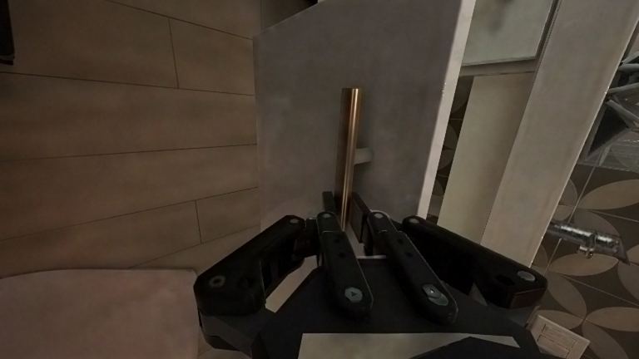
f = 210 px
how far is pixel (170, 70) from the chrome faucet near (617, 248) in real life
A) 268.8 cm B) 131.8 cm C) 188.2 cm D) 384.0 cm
B

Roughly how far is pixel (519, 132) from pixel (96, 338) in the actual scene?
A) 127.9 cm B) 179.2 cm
A

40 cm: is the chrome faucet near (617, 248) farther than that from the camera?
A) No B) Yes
B

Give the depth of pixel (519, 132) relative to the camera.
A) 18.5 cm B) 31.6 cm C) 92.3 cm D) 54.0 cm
B

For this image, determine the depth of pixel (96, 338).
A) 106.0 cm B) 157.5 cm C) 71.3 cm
C

